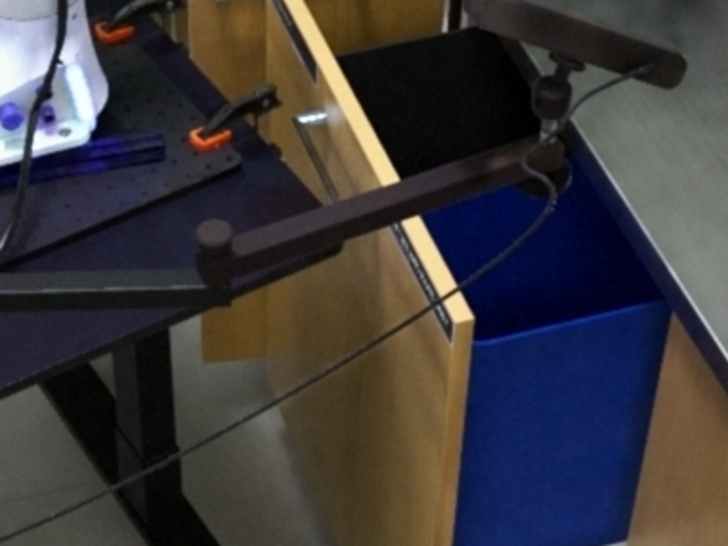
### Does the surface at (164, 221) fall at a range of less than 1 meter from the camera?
No.

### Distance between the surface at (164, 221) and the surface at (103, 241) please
Approx. 0.07 meters.

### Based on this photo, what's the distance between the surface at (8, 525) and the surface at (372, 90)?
Approx. 0.83 meters.

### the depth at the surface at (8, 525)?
Approx. 2.72 meters.

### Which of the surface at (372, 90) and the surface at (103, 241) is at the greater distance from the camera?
The surface at (372, 90).

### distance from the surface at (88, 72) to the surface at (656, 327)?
Approx. 0.63 meters.

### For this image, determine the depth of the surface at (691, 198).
Approx. 1.95 meters.

